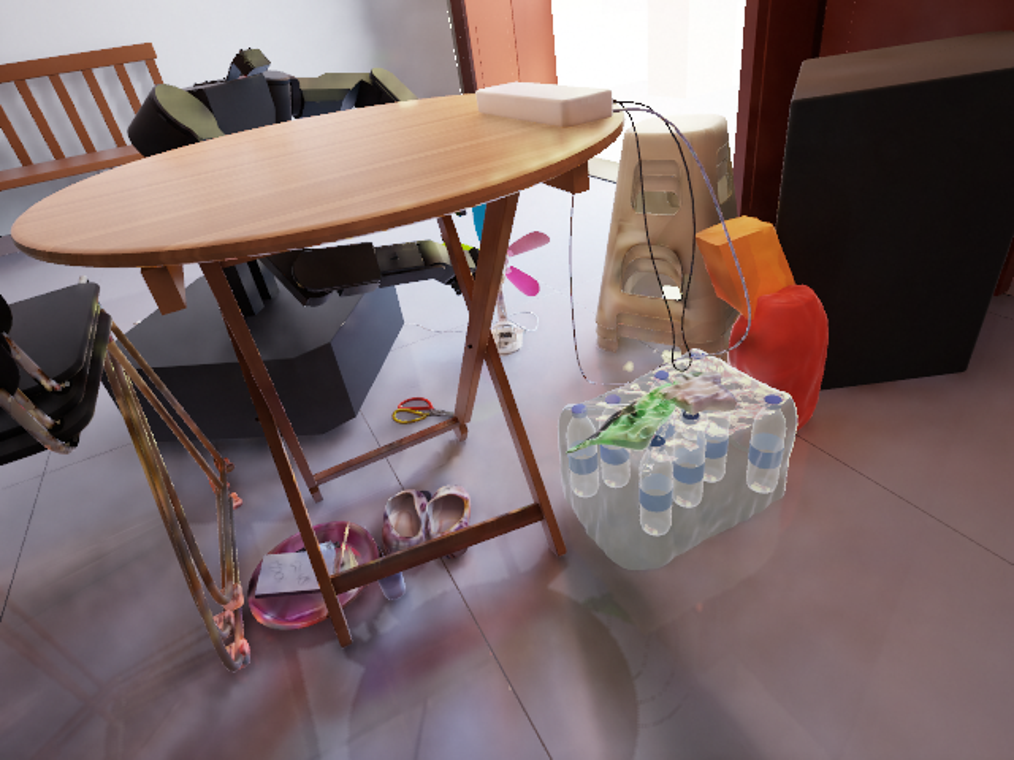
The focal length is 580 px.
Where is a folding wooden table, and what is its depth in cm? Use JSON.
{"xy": [140, 220], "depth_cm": 55.5}
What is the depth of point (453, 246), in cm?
98.2
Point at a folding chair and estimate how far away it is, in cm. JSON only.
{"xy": [43, 442], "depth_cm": 61.8}
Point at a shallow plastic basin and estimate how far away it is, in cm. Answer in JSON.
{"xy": [298, 618], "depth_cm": 98.1}
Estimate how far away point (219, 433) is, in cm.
138.5
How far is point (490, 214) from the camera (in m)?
0.746
